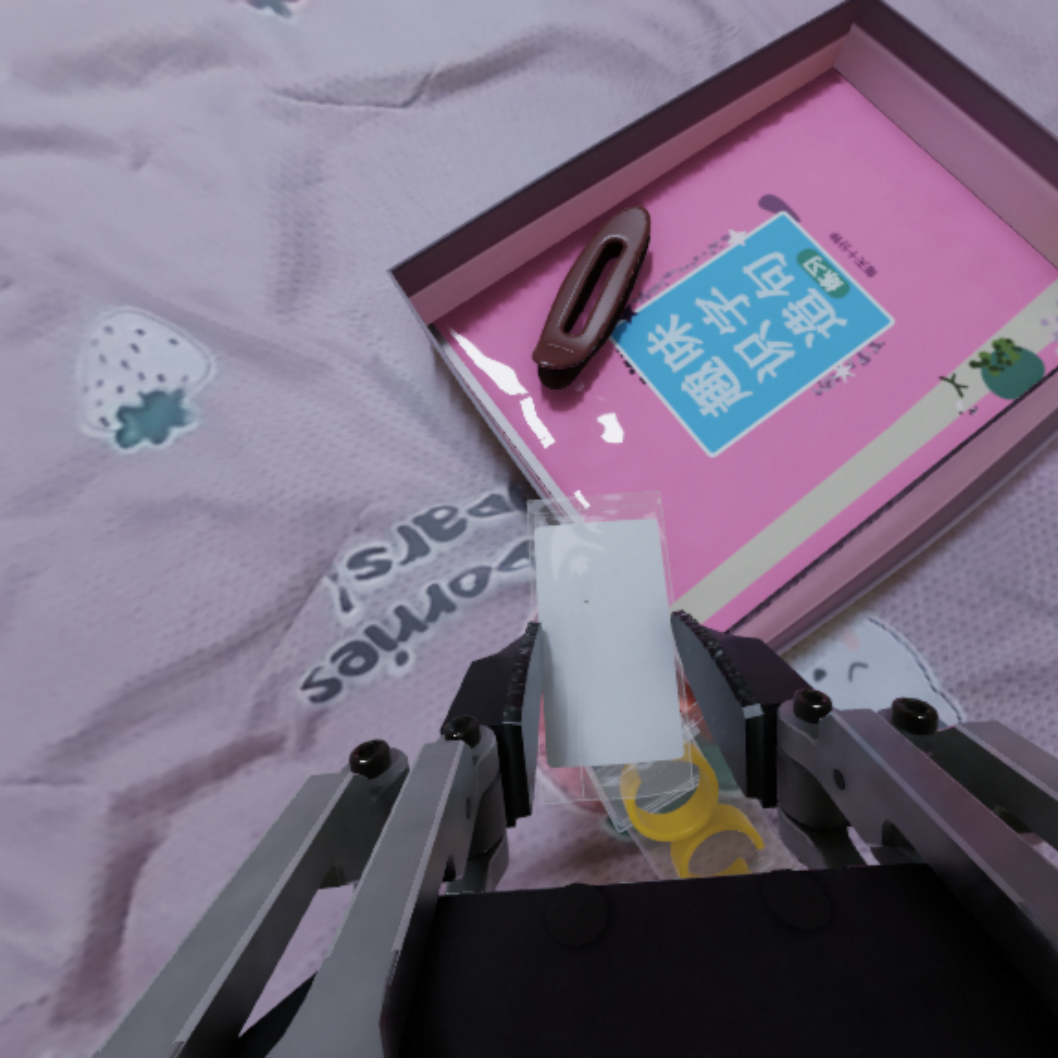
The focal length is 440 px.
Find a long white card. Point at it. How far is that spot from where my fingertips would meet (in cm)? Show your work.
Where the fingertips would meet: pixel (606, 635), depth: about 13.6 cm
Long white card: pixel (586, 675), depth: about 12.9 cm
Forward = object depth - fingertip depth = 12.9 - 13.6 = -0.7 cm
Right of the fingertips: about -0.6 cm
Down from the fingertips: about 1.1 cm
Distance = sqrt(forward^2 + right^2 + down^2) = sqrt((-0.7)^2 + (-0.6)^2 + 1.1^2) = 1.4 cm
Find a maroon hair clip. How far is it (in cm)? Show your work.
Position in the image: (619, 241)
Edge pixels: (547, 387), (638, 205)
Size in the image = sqrt((638 - 547)^2 + (387 - 205)^2) = 203 px
Physical size: about 11.0 cm
Depth = focal length * physical size / size in the image = 440 * 11.0 / 203 = 23.8 cm
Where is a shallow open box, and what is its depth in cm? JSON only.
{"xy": [970, 129], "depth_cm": 24.4}
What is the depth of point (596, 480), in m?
0.23
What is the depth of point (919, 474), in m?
0.22
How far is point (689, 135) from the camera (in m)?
0.25
